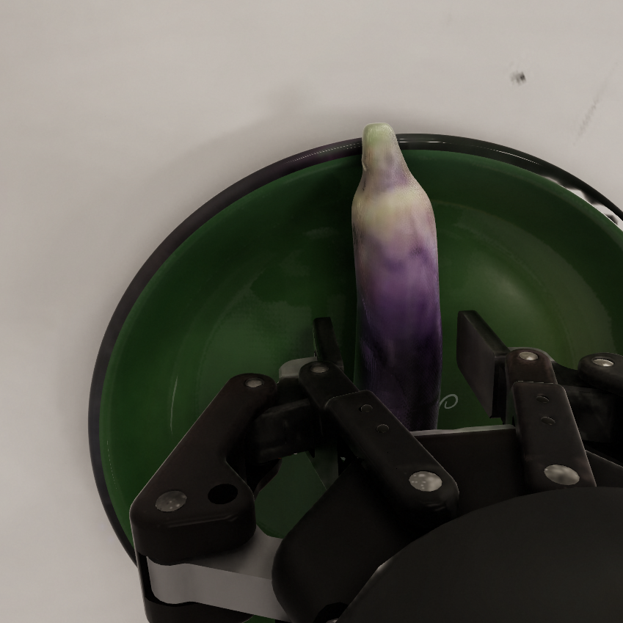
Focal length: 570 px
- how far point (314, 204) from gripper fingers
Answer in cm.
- 5.6 cm.
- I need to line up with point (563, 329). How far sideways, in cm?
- 7.2 cm right.
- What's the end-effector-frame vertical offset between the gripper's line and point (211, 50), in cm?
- 10.0 cm up.
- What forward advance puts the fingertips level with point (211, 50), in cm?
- 2.1 cm.
